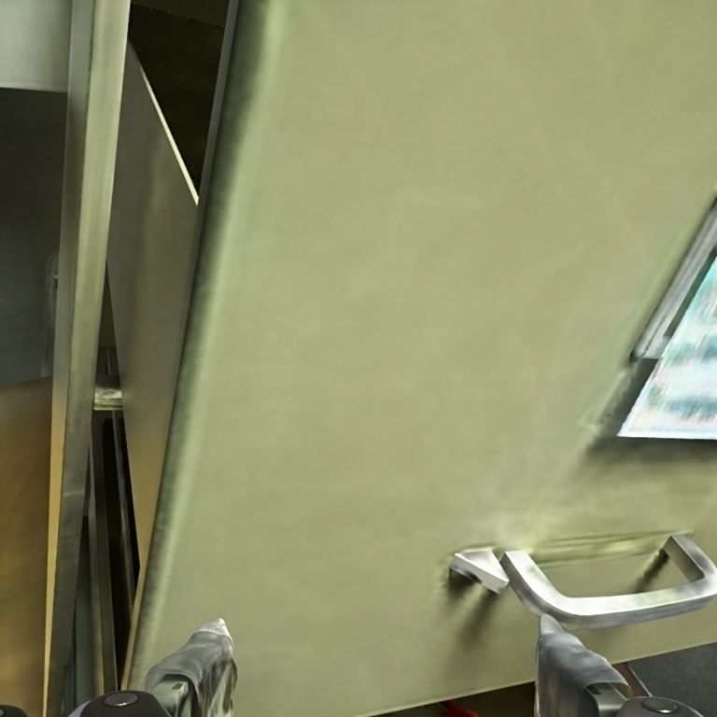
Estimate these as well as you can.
Query: Given the spot at pixel (x=95, y=159) and the spot at pixel (x=275, y=500), return the one closer to the camera.
(a) the spot at pixel (x=95, y=159)
(b) the spot at pixel (x=275, y=500)
Result: (b)
Query: Checking: how far is the spot at pixel (x=468, y=35) from my camera right now?
(a) 13.0 centimeters
(b) 23.2 centimeters
(c) 74.0 centimeters
(d) 41.4 centimeters
Result: (a)
Query: How far off is the spot at pixel (x=210, y=304) from whoever took this picture?
(a) 20.6 centimeters
(b) 14.3 centimeters
Result: (b)
